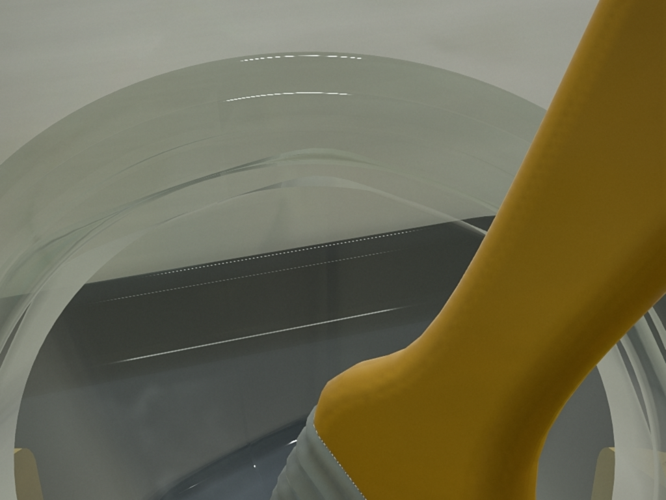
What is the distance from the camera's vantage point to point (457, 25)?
11.03 inches

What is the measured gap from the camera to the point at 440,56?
0.871ft

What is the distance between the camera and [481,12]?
0.940 ft

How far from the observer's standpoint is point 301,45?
0.269 metres

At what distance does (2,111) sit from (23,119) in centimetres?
1.0

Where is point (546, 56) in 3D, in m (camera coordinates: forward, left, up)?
(0.266, -0.087, 0.079)

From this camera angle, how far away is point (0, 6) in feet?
0.937

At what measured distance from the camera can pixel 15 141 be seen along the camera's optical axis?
23.1 centimetres

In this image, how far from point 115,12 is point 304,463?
268mm

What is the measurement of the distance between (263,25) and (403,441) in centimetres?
25.3

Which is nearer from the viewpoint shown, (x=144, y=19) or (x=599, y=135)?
(x=599, y=135)

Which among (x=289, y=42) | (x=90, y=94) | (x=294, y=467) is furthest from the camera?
(x=289, y=42)

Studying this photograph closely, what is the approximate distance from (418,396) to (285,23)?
25.3 cm

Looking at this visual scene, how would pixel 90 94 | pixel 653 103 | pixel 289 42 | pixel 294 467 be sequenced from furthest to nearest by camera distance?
pixel 289 42 > pixel 90 94 > pixel 294 467 > pixel 653 103

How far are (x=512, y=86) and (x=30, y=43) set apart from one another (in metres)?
0.196

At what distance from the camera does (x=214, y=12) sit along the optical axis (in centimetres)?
28.4

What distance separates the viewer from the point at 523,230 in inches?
1.69

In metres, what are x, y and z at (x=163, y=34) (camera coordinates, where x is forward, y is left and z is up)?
(0.273, 0.071, 0.090)

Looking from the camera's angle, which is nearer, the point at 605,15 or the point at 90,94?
the point at 605,15

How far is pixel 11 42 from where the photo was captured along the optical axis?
0.269m

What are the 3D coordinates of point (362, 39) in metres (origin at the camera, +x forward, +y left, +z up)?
(0.273, -0.012, 0.088)

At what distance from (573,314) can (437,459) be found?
0.71 inches

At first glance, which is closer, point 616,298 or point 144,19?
point 616,298
